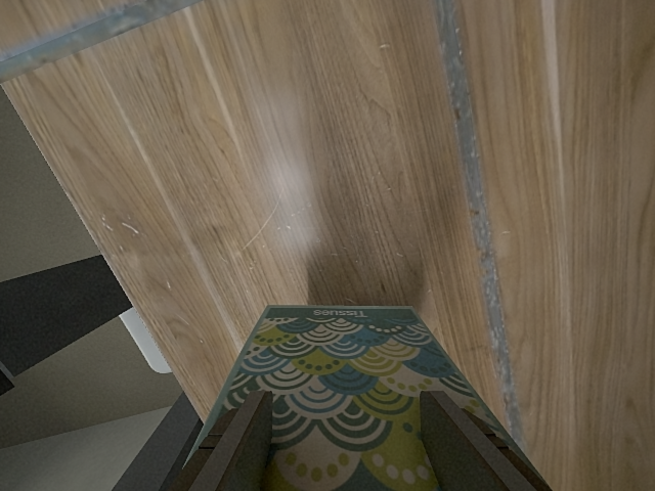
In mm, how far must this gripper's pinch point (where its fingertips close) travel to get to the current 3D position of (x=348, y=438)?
8

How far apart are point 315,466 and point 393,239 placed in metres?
0.233

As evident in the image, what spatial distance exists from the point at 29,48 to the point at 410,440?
1.491 ft

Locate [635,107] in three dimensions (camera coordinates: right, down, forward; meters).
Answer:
(0.335, -0.150, 0.233)

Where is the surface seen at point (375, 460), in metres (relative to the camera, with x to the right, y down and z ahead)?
(0.015, 0.069, 0.068)

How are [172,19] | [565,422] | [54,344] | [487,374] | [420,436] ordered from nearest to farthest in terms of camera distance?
[420,436] → [172,19] → [487,374] → [565,422] → [54,344]

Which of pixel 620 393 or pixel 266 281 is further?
pixel 620 393

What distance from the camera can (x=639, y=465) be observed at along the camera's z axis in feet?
1.197

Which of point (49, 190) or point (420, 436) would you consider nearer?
point (420, 436)

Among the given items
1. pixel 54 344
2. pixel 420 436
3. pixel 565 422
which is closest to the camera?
pixel 420 436

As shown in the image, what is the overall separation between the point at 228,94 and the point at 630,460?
2.702ft

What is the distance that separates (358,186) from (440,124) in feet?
0.363

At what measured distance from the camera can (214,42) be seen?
21.9 cm

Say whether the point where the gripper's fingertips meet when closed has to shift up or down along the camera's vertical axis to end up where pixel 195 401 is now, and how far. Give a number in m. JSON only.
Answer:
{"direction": "down", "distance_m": 0.181}

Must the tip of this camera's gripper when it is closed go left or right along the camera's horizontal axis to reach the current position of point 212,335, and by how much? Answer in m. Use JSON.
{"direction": "left", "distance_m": 0.169}

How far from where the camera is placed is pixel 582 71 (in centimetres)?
22.5

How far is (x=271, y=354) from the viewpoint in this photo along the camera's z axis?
0.369 ft

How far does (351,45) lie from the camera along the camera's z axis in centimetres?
21.9

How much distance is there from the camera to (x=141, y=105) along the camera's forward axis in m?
0.233

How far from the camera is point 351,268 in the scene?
0.278 meters

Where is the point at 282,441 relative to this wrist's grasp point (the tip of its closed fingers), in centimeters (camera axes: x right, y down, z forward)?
(-2.2, 0.7, 0.2)

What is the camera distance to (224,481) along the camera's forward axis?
0.138ft

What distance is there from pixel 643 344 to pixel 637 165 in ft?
0.850

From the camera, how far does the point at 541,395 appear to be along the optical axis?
32.8 cm

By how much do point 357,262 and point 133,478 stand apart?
0.744m

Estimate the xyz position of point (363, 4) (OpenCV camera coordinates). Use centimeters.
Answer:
(3.6, -23.8, 21.1)

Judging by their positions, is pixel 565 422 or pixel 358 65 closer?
pixel 358 65
